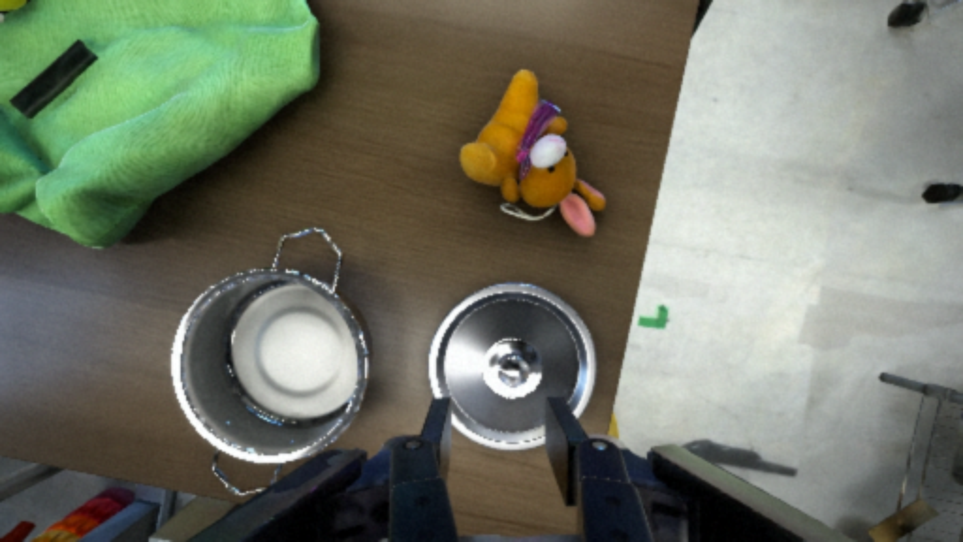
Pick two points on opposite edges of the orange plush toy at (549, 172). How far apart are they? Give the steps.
True size ≈ 7.5 cm
Edges: (493, 116), (592, 216)
Apparent size = √((592 - 493)² + (216 - 116)²) = 141 px
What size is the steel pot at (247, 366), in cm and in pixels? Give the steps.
True size ≈ 9.9 cm
Edges: (221, 280), (332, 441)
Apparent size = √((332 - 221)² + (441 - 280)²) = 196 px
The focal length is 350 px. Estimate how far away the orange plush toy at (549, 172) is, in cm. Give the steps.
Distance from the camera = focal length × true size / apparent size = 350 × 7.5 / 141 = 18.6 cm
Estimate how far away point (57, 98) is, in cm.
19.4
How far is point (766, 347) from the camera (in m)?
0.912
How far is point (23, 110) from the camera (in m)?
0.190
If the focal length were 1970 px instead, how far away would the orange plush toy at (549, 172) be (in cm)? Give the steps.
Distance from the camera = focal length × true size / apparent size = 1970 × 7.5 / 141 = 104.8 cm
